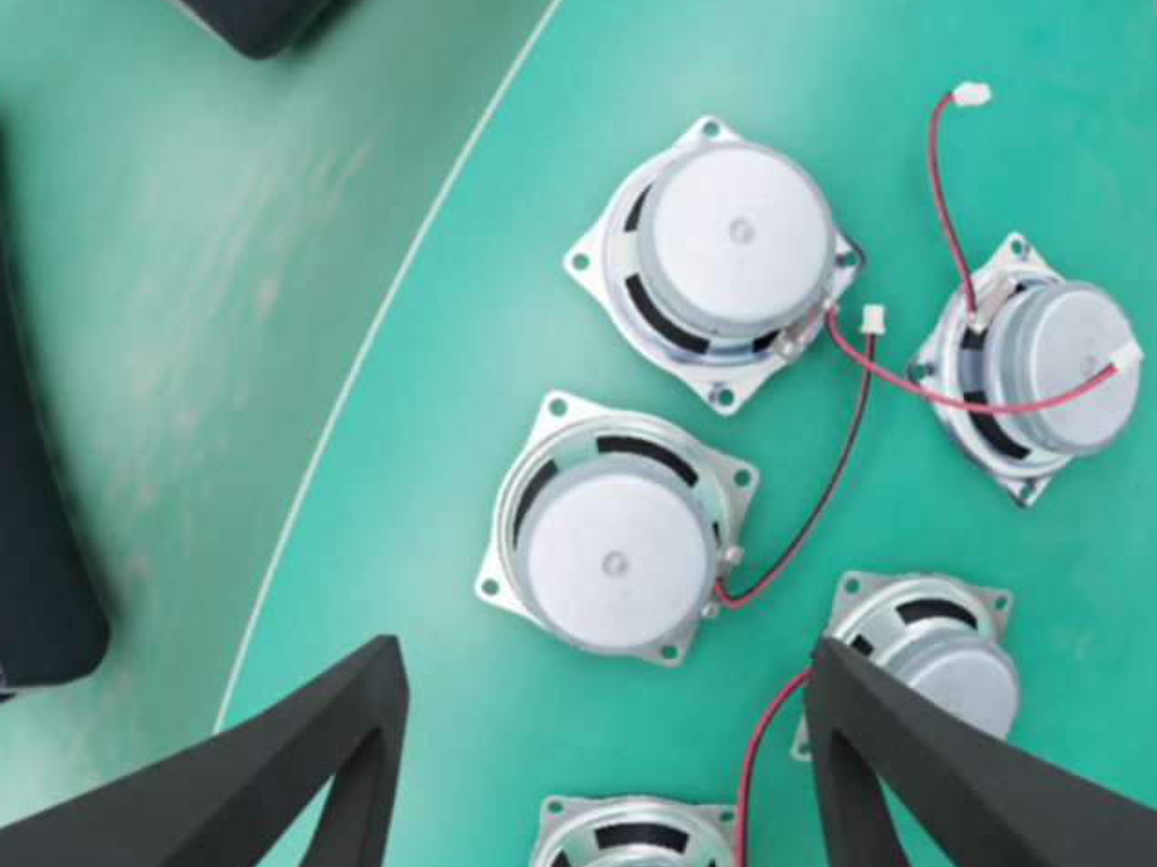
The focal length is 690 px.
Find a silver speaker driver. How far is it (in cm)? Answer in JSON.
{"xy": [610, 484], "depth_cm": 15.0}
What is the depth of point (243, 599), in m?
0.189
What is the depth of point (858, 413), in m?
0.170
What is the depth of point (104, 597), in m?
0.190
